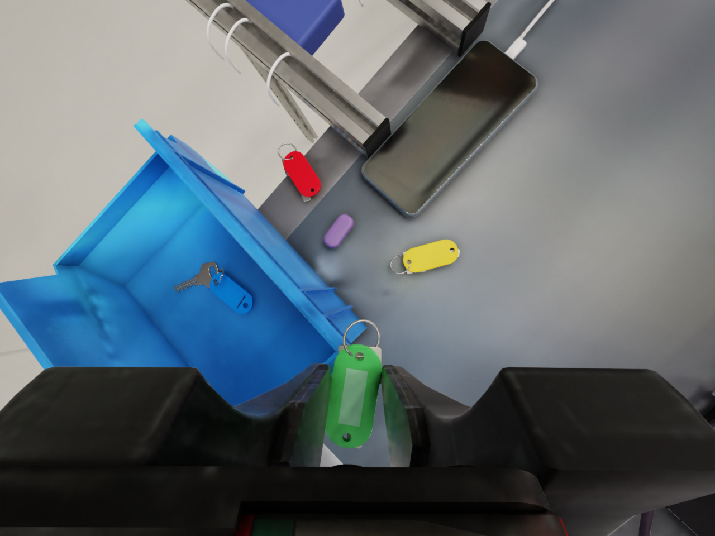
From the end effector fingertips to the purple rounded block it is 0.17m.
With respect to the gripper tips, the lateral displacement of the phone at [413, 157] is 0.05m to the right.
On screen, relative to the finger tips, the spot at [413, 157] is higher.
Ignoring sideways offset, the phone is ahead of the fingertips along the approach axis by 0.20m.
